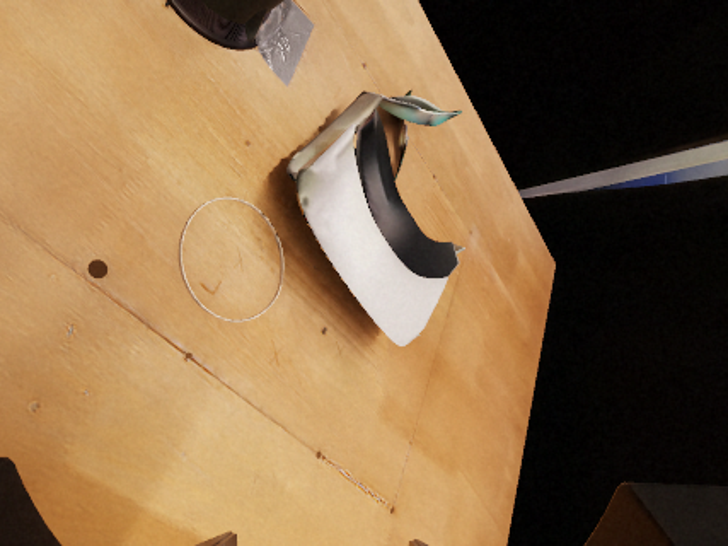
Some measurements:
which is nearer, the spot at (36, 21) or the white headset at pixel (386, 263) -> The spot at (36, 21).
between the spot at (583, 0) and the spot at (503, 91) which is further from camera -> The spot at (503, 91).
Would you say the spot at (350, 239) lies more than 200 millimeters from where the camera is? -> Yes.
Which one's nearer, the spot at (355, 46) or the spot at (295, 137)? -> The spot at (295, 137).
